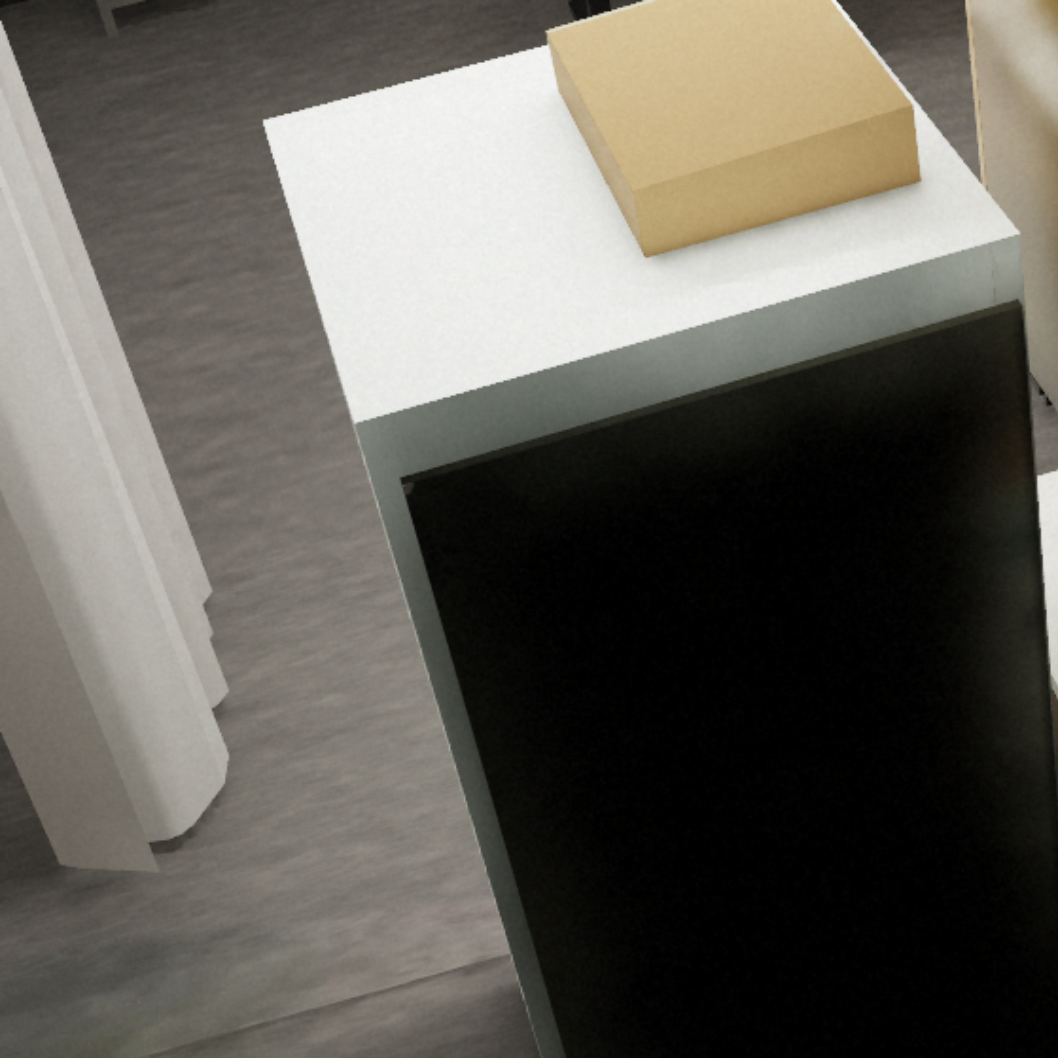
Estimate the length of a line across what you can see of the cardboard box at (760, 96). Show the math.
Real span ≈ 36.1 cm
Opposite edges: (587, 145), (879, 64)
Span in pixels = √((879 − 587)² + (145 − 64)²) = 303 px
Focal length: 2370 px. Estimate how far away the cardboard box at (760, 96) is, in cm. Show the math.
Depth = focal length × real span ÷ span in pixels = 2370 × 36.1 ÷ 303 = 282.4 cm
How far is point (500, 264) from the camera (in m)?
2.73
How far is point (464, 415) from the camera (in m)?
2.56
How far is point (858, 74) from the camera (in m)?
2.75
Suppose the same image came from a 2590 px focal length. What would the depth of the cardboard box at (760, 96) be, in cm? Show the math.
Depth = focal length × real span ÷ span in pixels = 2590 × 36.1 ÷ 303 = 308.6 cm
